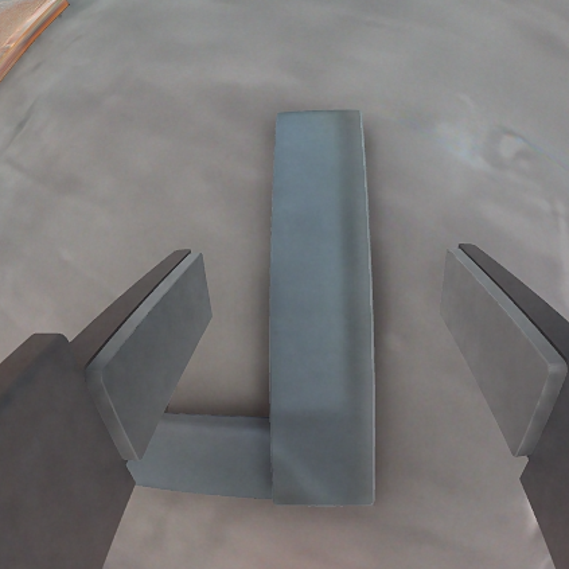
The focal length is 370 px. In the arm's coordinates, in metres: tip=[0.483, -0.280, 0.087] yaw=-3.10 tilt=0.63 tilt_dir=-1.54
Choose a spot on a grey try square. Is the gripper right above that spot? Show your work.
Grey try square: at (318, 332)
Going straight down, the gripper lands at: (325, 299)
Offset right in the picture ≈ -0.002 m
Offset up in the picture ≈ -0.010 m
Picture right, in the arm's axes = (cos(yaw), sin(yaw)) = (cos(-3.10), sin(-3.10)) = (-0.999, -0.042)
Picture up, in the arm's axes = (-sin(yaw), cos(yaw)) = (0.042, -0.999)
Move = offset right × picture right + offset up × picture up = -0.002 × (-0.999, -0.042) + (-0.010) × (0.042, -0.999) = (0.002, 0.010) m
New position = tip + move = (0.483, -0.280) + (0.002, 0.010) = (0.485, -0.270) m
Distance to move = √(0.002² + 0.010²) = 0.010 m
Lined up (within 0.02 m)? 0.010 < 0.02, so yes
